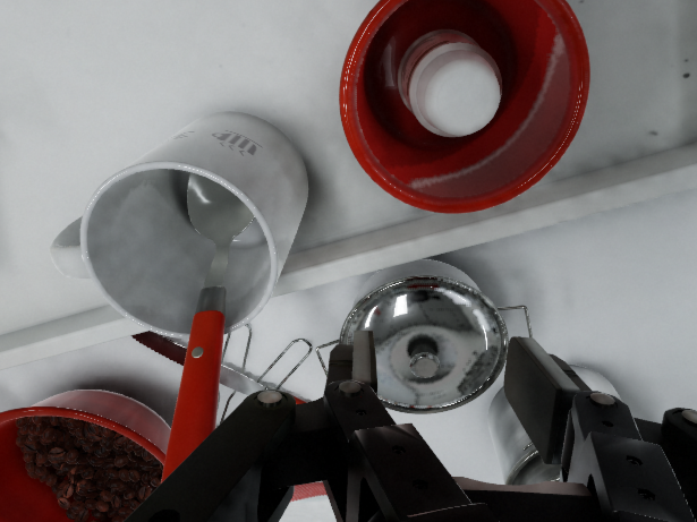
Give me the range from the camera to the shaker at [472, 88]. [centimeters] Number only.
=> 18.9
Give me the range from the camera to the small steel pot at [424, 265]. [centimeters] Number only.
=> 29.6
Give me the range from the camera to the red mug at [517, 8]. [centimeters] Number only.
=> 20.2
Give me the range from the camera to the spot at pixel [600, 429]. [centimeters] Number only.
=> 10.8
Give me the range from the camera to the spot at pixel [142, 384]. [centimeters] Number only.
=> 36.5
Give me the range from the camera to the spot at pixel [149, 180]. [centimeters] Number only.
=> 24.7
distance from camera to the spot at pixel [586, 451], in centimeters? Number only.
=> 9.9
Which has the larger distance to the camera, the spot at pixel [631, 420] or the spot at pixel [545, 207]?
=> spot at pixel [545, 207]
